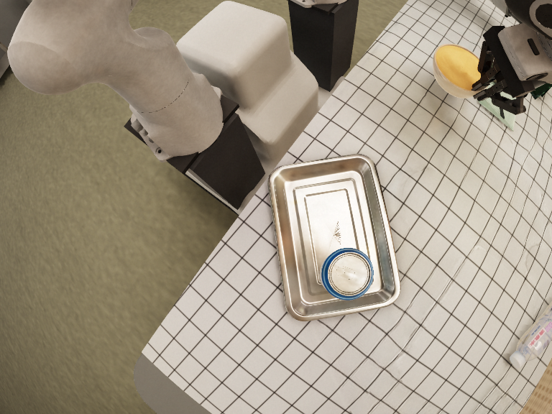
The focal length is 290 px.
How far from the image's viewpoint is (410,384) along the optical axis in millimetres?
385

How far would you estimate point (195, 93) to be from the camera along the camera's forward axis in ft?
1.392

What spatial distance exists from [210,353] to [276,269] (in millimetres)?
189

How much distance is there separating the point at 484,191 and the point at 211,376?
0.595 metres

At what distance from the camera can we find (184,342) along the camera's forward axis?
17.60 inches

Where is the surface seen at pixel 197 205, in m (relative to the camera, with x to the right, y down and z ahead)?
(-0.357, -0.005, 1.271)

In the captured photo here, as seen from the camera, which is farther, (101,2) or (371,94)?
(371,94)

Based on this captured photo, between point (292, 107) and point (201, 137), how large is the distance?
0.338 meters

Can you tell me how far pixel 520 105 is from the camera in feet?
0.989

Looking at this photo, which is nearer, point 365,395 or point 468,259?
point 365,395

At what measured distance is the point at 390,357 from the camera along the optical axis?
0.402m

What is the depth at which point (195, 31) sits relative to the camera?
0.569 meters

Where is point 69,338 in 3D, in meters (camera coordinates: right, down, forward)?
(-1.157, 0.734, 1.199)

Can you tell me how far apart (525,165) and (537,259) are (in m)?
0.194

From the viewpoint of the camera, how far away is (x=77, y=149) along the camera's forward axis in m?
1.459

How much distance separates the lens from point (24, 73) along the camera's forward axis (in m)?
0.170

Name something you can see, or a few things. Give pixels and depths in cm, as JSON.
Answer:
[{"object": "clear bottle", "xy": [532, 349], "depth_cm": 31.7}]

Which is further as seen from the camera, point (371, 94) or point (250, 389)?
point (371, 94)
